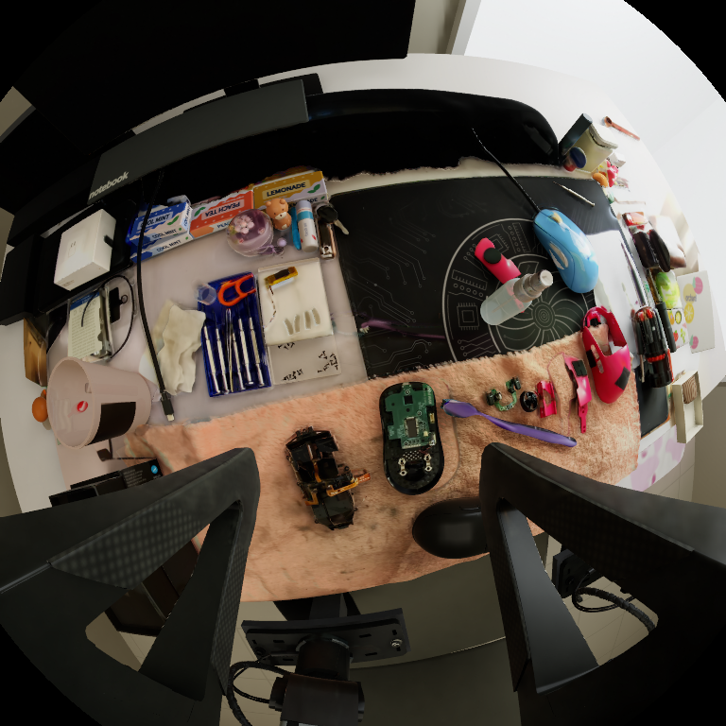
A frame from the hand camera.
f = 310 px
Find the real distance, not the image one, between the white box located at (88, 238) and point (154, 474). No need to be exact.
0.29 m
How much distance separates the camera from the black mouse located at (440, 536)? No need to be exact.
0.25 m
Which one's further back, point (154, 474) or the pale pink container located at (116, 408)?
Point (154, 474)
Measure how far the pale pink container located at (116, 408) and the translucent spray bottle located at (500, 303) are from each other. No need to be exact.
0.37 m
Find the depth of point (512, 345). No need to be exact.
0.31 m
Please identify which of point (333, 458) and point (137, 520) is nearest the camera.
Point (137, 520)
